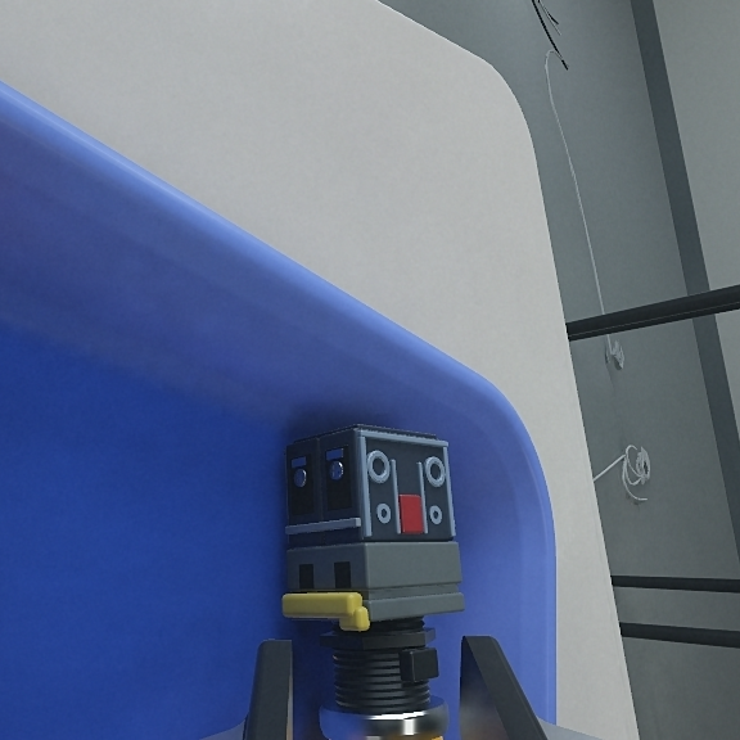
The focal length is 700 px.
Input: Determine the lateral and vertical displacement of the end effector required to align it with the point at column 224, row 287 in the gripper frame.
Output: Shift 2.9 centimetres to the left and 7.6 centimetres up.
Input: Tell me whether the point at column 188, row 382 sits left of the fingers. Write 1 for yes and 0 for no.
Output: 1
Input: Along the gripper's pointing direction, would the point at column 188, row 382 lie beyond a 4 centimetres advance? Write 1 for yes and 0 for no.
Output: 0
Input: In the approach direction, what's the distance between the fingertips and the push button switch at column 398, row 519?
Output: Around 2.3 centimetres to go.
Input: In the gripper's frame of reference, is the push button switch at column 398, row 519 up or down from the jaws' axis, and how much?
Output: Move the gripper 2.4 centimetres up.
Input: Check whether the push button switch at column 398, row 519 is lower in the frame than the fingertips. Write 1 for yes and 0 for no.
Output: 0.
